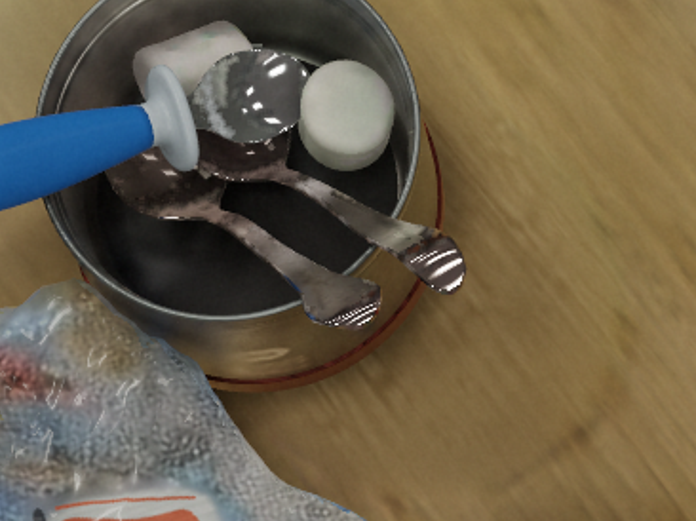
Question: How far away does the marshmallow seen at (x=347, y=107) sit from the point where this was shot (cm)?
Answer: 99.7 centimeters

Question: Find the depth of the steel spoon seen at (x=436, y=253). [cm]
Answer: 92.3 centimeters

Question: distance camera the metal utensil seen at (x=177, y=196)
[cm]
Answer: 101.8 centimeters

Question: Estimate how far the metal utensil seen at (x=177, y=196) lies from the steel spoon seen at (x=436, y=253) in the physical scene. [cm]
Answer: 12.3 centimeters

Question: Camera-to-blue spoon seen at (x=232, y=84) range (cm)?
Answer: 100.1 centimeters

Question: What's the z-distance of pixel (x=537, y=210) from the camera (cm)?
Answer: 104.3 centimeters

